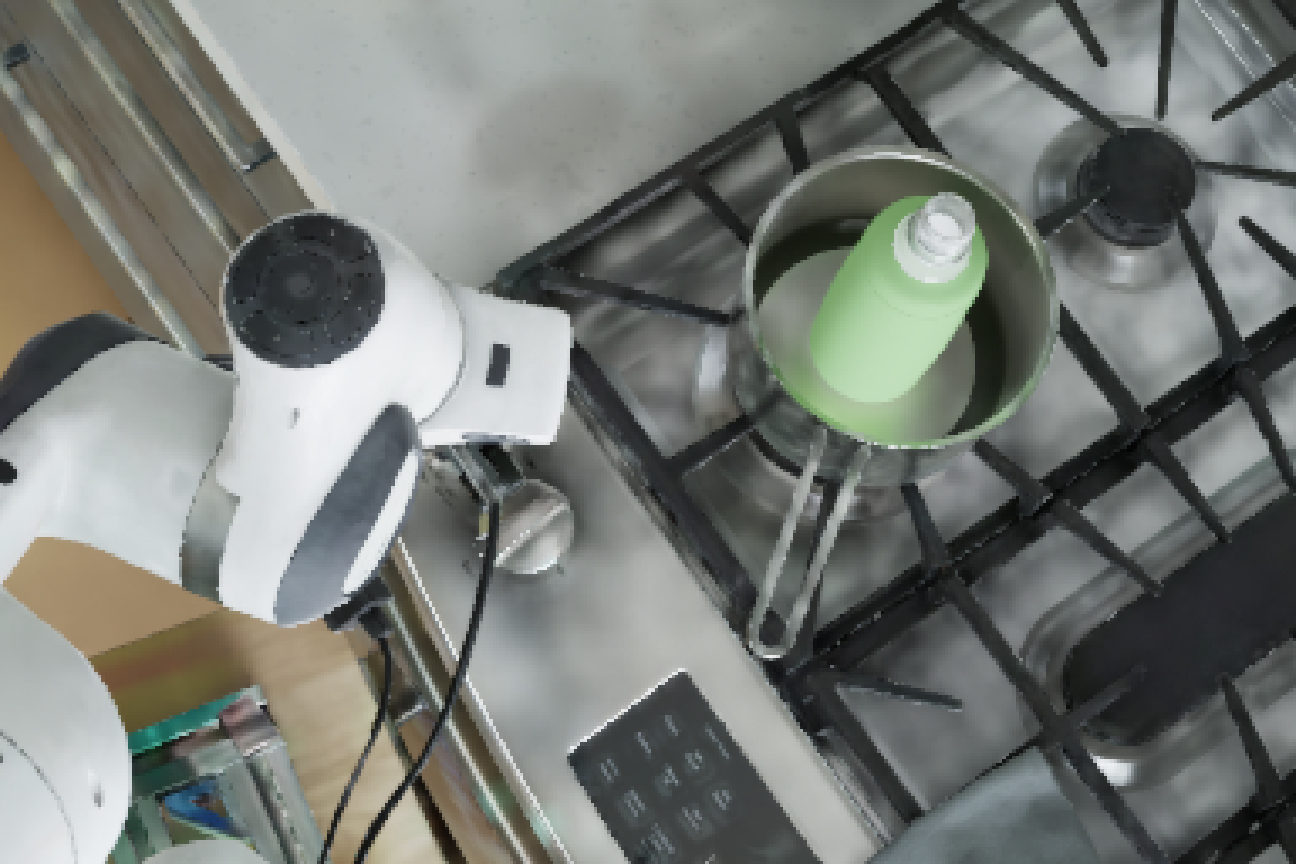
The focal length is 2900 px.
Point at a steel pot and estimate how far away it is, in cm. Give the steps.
Pixel: (838, 190)
Opposite edges: (739, 289), (934, 474)
Size in pixels = √((934 − 739)² + (474 − 289)²) = 269 px
True size ≈ 14.8 cm
Distance = focal length × true size / size in pixels = 2900 × 14.8 / 269 = 159.6 cm
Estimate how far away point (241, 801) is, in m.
1.67
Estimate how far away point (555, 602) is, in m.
1.60
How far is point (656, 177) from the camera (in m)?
1.65
